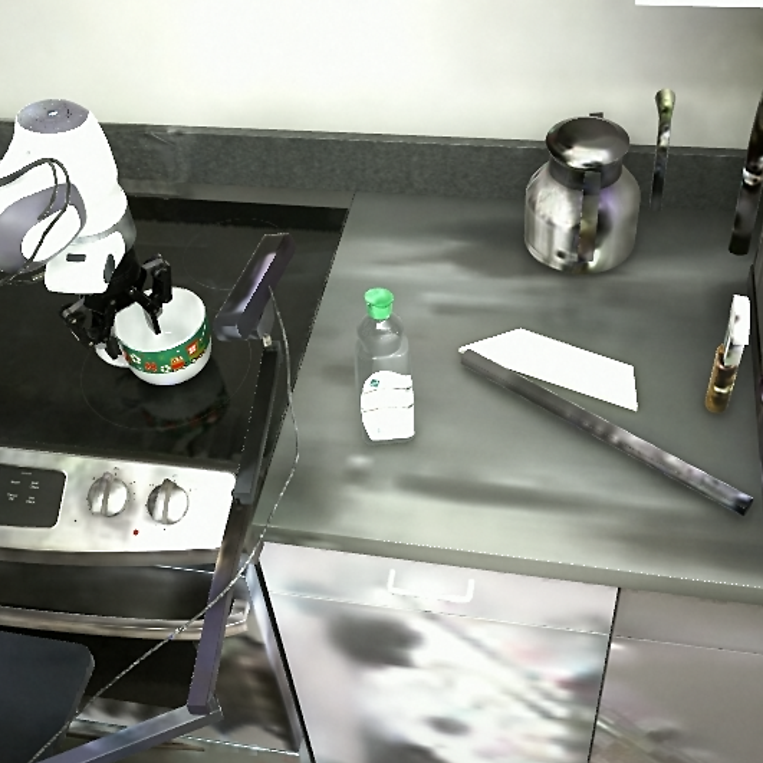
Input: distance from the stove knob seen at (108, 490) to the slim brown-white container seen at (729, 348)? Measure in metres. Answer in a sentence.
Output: The distance separating the stove knob seen at (108, 490) and the slim brown-white container seen at (729, 348) is roughly 0.76 m.
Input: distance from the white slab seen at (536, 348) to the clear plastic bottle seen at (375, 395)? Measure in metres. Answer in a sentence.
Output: The white slab seen at (536, 348) and the clear plastic bottle seen at (375, 395) are 0.26 m apart.
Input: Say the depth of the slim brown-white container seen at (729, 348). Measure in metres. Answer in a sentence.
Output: In camera coordinates, the slim brown-white container seen at (729, 348) has a depth of 1.22 m.
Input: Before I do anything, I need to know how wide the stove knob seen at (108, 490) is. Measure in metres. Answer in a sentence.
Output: The span of the stove knob seen at (108, 490) from edge to edge is 0.05 m.
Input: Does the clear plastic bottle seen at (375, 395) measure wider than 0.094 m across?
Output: No.
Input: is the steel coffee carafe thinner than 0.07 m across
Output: No.
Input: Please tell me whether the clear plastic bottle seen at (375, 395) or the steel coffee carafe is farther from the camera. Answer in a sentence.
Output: Seen from the camera, of the clear plastic bottle seen at (375, 395) and the steel coffee carafe the further one is the steel coffee carafe.
